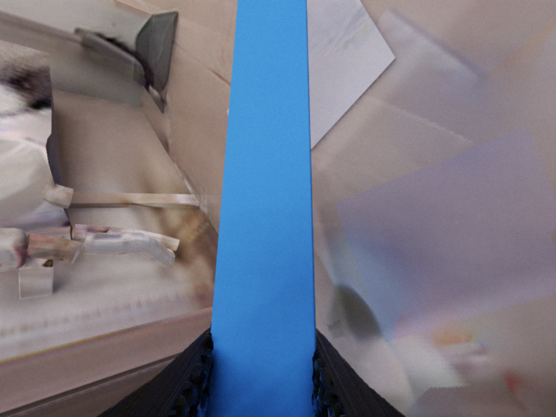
sensor-to-point at (466,267) distance ... 0.280 m
less depth (the point at (181,237) vs the point at (233,383)) ... the point at (233,383)
closest between the point at (309,235) and the point at (498,300) ... the point at (309,235)
the point at (195,119) z-depth ... 0.745 m
